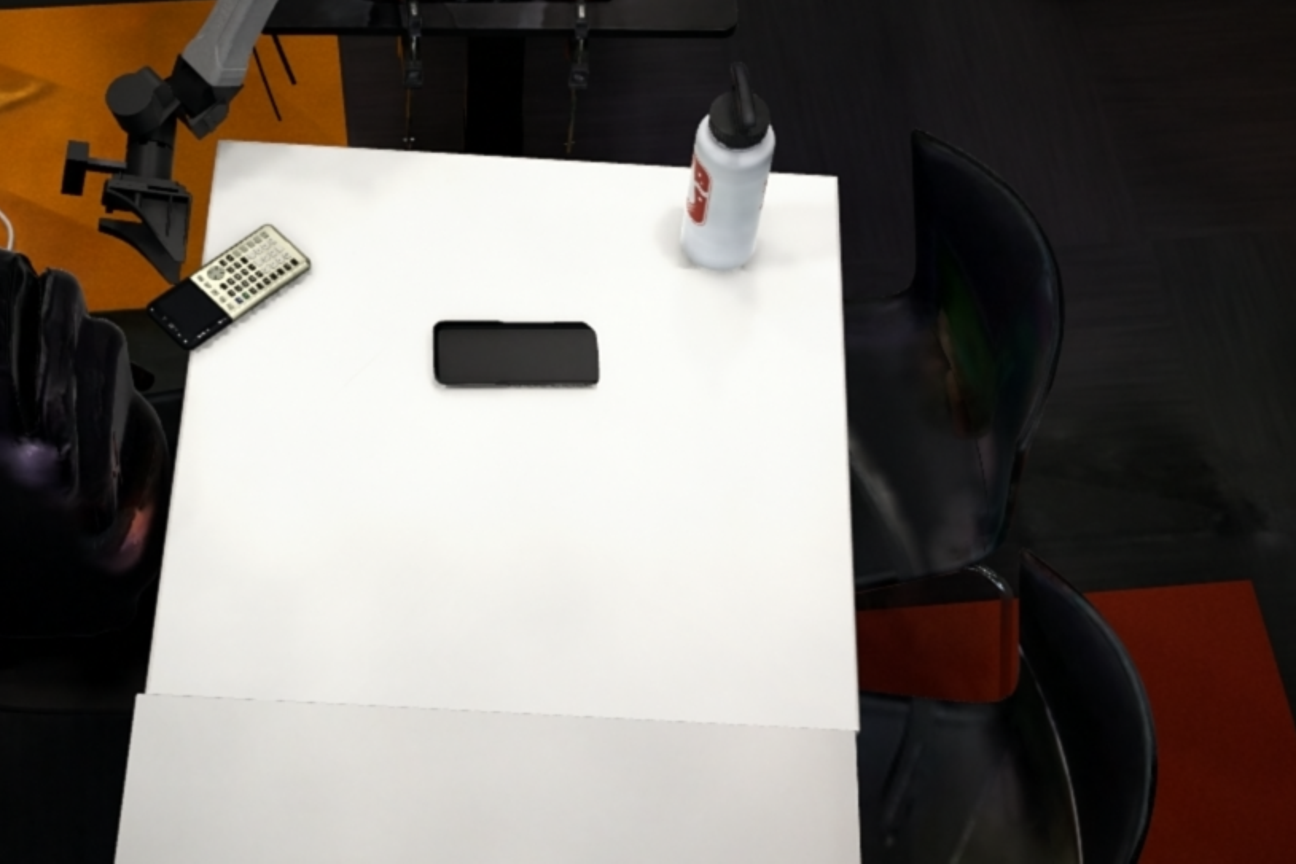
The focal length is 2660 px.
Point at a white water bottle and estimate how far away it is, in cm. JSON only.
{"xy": [715, 228], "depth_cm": 312.1}
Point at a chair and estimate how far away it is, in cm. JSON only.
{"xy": [922, 455], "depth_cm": 337.0}
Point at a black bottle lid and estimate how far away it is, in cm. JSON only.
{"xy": [731, 126], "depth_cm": 300.7}
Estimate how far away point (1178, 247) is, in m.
4.17
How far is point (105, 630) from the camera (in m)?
3.14
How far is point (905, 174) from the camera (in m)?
4.22
